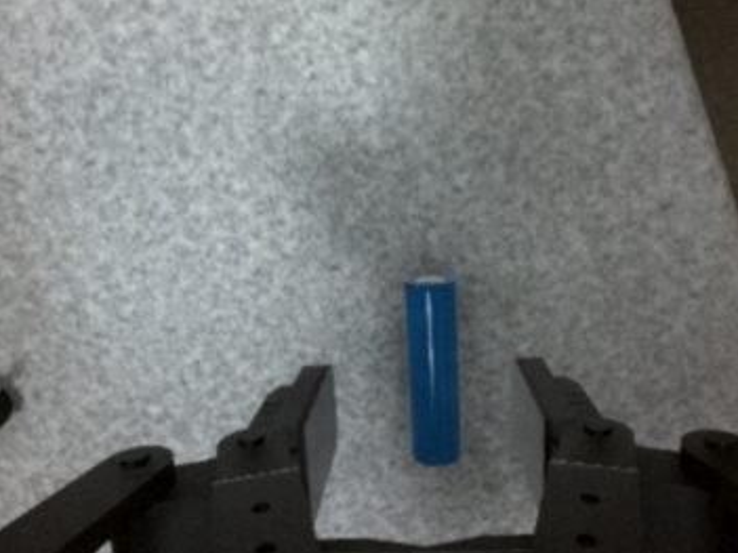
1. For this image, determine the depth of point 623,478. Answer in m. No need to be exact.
The camera is 0.09 m from point 623,478.
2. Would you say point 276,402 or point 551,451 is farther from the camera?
That's point 276,402.
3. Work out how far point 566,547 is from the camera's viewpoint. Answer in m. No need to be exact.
Somewhere near 0.07 m.
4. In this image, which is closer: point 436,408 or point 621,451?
Should be point 621,451.
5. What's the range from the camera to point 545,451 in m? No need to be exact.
It's roughly 0.12 m from the lens.
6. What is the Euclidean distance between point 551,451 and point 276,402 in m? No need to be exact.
Estimated: 0.06 m.
